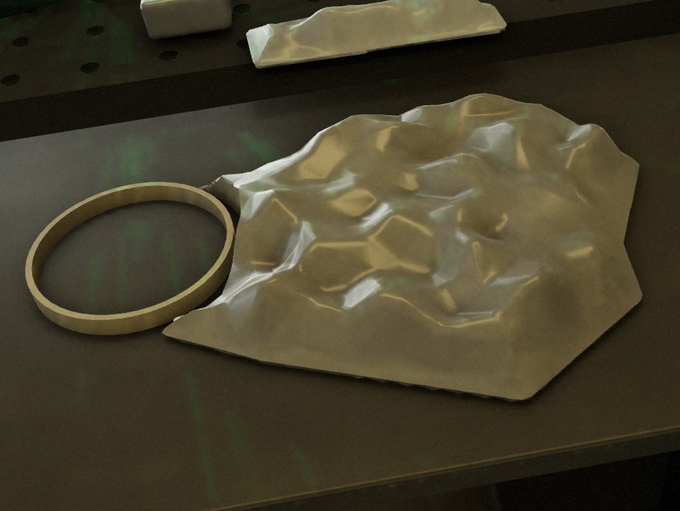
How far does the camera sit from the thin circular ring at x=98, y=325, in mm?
Approximately 203 millimeters.
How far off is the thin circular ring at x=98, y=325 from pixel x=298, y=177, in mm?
I'd say 61 millimeters.
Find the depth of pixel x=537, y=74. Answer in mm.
Its depth is about 273 millimeters.
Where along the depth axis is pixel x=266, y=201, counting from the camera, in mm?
Approximately 209 millimeters.
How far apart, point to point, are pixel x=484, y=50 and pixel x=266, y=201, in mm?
Looks like 107 millimeters.
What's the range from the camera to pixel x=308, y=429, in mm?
179 millimeters.
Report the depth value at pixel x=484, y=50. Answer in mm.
Approximately 279 millimeters.
